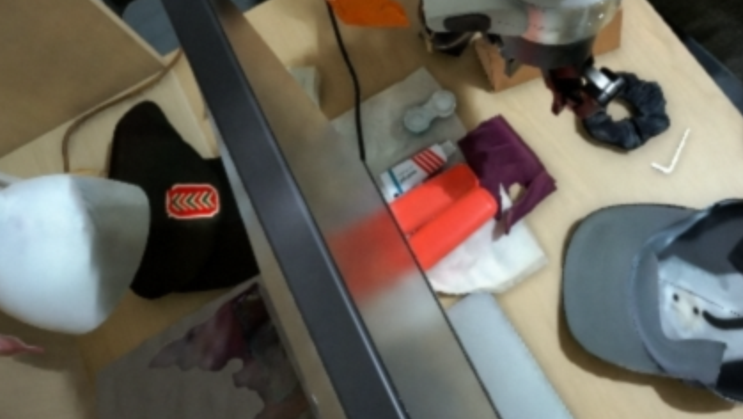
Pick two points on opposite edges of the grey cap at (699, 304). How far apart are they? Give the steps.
Real size ≈ 17.9 cm
Opposite edges: (693, 386), (707, 207)
Size in the image = sqrt((707 - 693)^2 + (386 - 207)^2) = 180 px
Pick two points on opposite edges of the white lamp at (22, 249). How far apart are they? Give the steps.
Real size ≈ 9.3 cm
Opposite edges: (17, 319), (28, 179)
Size in the image = sqrt((28 - 17)^2 + (319 - 179)^2) = 140 px
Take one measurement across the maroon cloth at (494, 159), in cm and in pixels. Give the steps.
Real size ≈ 11.5 cm
Opposite edges: (471, 130), (533, 209)
Size in the image = sqrt((533 - 471)^2 + (209 - 130)^2) = 100 px
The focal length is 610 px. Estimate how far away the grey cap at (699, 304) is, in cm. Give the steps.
Distance from the camera = focal length * real size / size in the image = 610 * 17.9 / 180 = 60.7 cm
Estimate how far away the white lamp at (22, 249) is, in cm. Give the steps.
Distance from the camera = focal length * real size / size in the image = 610 * 9.3 / 140 = 40.5 cm
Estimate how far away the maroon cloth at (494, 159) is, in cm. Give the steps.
Distance from the camera = focal length * real size / size in the image = 610 * 11.5 / 100 = 70.2 cm
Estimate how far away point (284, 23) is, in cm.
79.2
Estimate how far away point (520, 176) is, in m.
0.69
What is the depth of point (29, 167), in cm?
74.7
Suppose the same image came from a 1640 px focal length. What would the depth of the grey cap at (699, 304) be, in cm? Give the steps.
Distance from the camera = focal length * real size / size in the image = 1640 * 17.9 / 180 = 163.1 cm
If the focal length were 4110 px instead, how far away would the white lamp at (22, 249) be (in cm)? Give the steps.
Distance from the camera = focal length * real size / size in the image = 4110 * 9.3 / 140 = 273.0 cm
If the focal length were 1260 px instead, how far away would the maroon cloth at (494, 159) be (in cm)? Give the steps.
Distance from the camera = focal length * real size / size in the image = 1260 * 11.5 / 100 = 144.9 cm
